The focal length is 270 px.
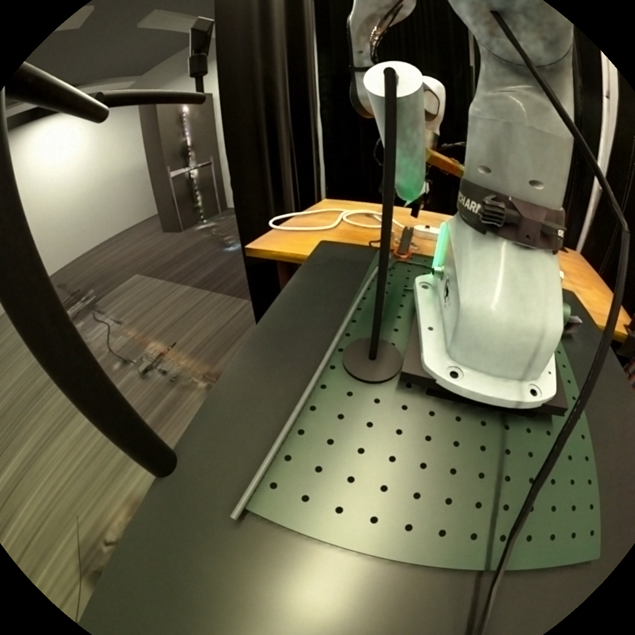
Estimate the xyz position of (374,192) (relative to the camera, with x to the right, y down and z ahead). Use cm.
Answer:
(25.5, -55.7, 108.7)

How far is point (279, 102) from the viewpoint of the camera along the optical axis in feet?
2.350

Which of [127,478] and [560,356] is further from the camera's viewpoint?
[127,478]

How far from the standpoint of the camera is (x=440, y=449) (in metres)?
0.182

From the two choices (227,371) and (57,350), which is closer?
(57,350)

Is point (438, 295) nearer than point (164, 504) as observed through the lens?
No

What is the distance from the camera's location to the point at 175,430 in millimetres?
1055

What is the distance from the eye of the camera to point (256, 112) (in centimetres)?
64.1

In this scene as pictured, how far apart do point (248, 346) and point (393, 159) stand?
244 mm

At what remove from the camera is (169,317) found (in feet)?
5.775

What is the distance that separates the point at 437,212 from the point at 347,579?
1.184m

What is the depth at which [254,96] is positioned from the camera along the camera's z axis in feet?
1.985

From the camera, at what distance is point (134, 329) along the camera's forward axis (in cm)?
166.7

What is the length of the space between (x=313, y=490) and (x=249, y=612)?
10.9 centimetres

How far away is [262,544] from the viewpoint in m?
0.140

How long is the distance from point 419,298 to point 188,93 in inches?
18.92

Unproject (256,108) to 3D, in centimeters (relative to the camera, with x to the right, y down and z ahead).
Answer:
(-18.7, -64.2, 63.5)
